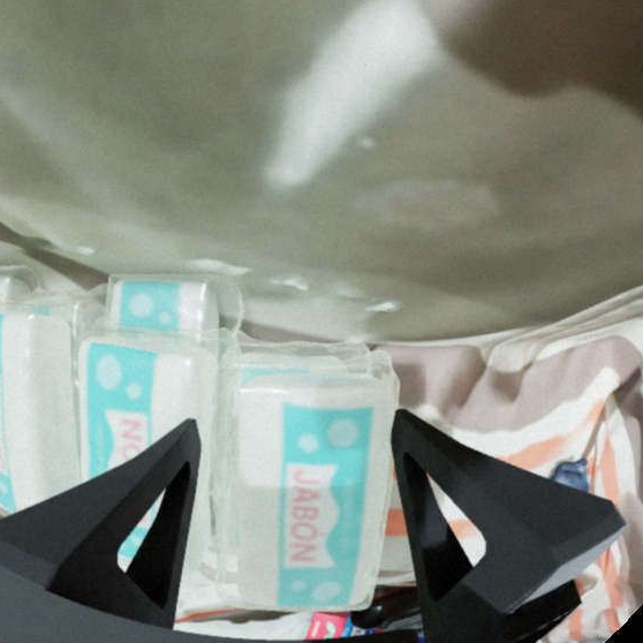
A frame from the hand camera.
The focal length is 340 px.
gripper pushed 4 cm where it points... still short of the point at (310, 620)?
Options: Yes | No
No
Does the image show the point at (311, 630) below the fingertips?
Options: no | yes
yes
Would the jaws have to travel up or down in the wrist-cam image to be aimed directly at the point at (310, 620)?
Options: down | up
down
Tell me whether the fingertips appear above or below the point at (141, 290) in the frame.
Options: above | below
below
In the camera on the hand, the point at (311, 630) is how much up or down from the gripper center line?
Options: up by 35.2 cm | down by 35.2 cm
down by 35.2 cm
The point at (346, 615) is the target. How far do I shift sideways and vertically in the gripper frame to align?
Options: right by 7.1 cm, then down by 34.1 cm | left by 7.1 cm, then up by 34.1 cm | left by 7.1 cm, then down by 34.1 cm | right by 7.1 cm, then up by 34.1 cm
right by 7.1 cm, then down by 34.1 cm
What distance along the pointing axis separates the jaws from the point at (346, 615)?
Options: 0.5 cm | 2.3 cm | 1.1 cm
2.3 cm
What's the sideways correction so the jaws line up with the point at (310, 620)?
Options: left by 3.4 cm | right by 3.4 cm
right by 3.4 cm
